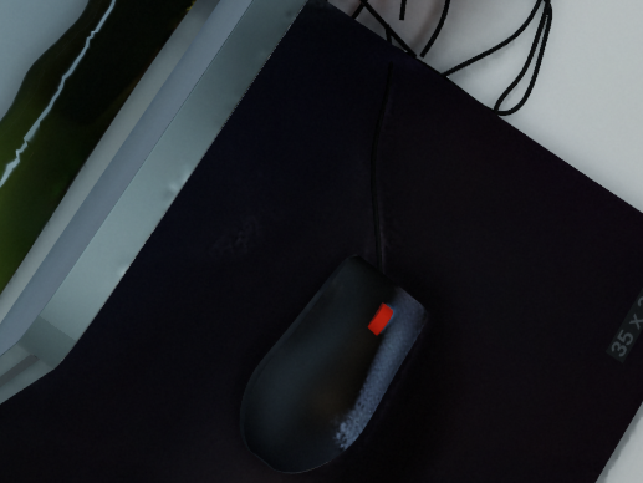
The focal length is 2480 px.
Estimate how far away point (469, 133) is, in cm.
132.6
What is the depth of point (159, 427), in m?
1.257
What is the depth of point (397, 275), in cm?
130.0
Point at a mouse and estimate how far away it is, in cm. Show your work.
Position in the image: (281, 423)
Endpoints: (261, 459), (399, 286)
Apparent size = sqrt((399 - 261)**2 + (459 - 286)**2) = 221 px
True size ~ 11.5 cm
Depth = focal length * true size / apparent size = 2480 * 11.5 / 221 = 129.0 cm
